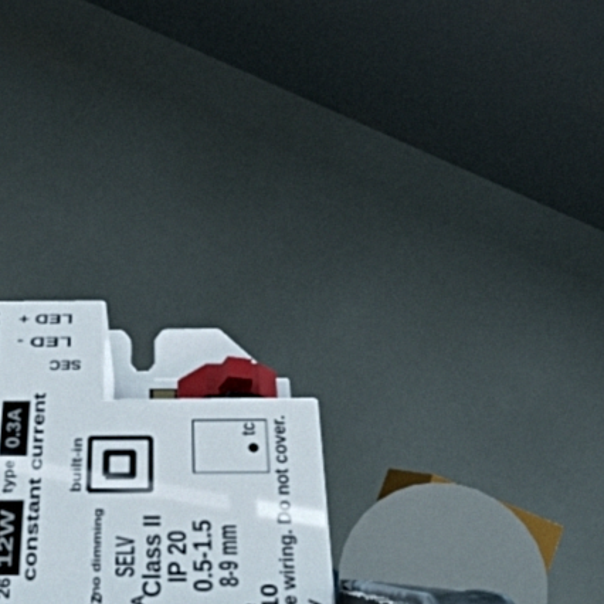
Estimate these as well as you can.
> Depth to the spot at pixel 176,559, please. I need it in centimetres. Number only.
9.3
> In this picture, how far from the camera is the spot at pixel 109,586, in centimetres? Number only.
9.1
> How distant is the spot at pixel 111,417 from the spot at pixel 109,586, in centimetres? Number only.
1.9
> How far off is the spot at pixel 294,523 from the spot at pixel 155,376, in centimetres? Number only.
4.1
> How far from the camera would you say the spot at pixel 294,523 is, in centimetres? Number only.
9.7
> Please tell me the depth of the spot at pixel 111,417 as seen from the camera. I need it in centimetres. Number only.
10.1
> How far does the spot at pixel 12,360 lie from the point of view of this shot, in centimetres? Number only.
10.3
